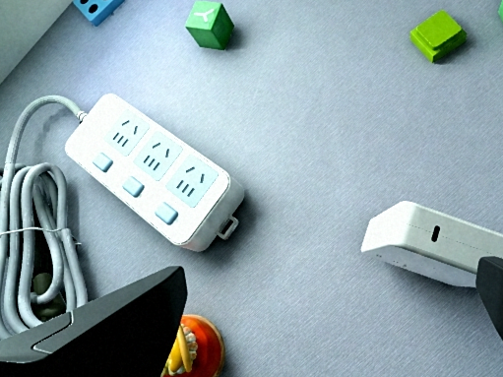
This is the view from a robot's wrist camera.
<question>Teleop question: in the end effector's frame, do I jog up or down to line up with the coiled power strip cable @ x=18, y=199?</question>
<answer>down</answer>
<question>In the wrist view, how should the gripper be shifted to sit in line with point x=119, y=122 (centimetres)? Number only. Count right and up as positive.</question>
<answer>-16.9, +2.3</answer>
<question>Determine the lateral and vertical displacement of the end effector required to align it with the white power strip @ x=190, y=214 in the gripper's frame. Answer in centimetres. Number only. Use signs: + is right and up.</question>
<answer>-9.5, -4.0</answer>
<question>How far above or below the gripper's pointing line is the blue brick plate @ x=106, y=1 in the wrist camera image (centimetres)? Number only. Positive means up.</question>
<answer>+13.9</answer>
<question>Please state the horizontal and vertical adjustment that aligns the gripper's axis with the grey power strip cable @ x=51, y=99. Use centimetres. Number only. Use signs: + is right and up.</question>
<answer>-25.9, +4.0</answer>
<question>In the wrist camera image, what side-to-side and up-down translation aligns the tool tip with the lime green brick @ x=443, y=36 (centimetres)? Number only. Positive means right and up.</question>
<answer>+10.5, +9.0</answer>
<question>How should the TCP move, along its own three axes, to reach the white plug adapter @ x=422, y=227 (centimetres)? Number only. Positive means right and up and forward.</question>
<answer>+5.3, -1.5, +8.0</answer>
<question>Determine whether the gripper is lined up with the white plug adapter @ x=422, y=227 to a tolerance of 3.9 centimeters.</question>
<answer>No</answer>
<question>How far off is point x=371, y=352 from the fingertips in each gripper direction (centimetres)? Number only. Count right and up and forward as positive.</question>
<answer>+4.1, -12.4, +11.8</answer>
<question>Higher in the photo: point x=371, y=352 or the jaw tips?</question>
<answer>The jaw tips</answer>
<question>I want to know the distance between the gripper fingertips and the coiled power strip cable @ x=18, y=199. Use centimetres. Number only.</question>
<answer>34.1</answer>
